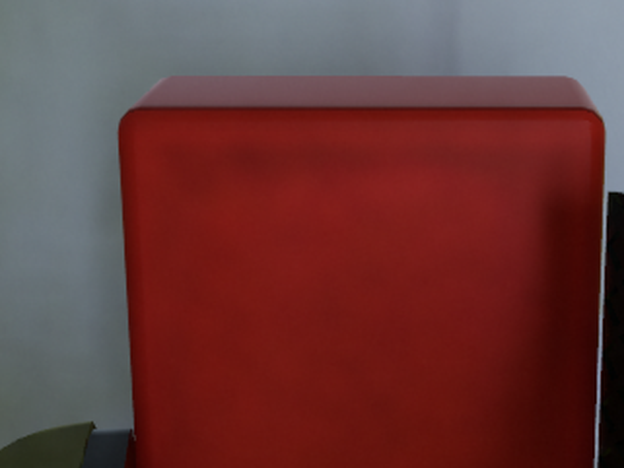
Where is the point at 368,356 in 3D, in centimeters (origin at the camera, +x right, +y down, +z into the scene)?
(0.4, 0.8, 8.7)

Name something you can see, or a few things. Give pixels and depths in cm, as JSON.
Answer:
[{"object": "red block", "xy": [385, 383], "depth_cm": 8.7}]

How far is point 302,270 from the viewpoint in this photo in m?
0.086

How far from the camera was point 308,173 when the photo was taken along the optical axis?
0.084 meters

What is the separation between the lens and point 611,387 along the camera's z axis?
0.073m

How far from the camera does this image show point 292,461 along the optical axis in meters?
0.089

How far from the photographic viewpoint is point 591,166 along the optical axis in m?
0.082

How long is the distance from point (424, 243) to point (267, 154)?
1.1 cm

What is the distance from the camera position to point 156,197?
85 mm

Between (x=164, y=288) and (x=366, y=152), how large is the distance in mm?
15

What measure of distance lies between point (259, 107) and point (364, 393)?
1.9 centimetres

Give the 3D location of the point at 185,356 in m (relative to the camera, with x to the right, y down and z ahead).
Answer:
(-0.008, 0.008, 0.088)

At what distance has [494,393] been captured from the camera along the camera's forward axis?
3.42 inches

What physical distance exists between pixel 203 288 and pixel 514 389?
20 mm

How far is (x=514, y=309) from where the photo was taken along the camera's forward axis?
0.085m
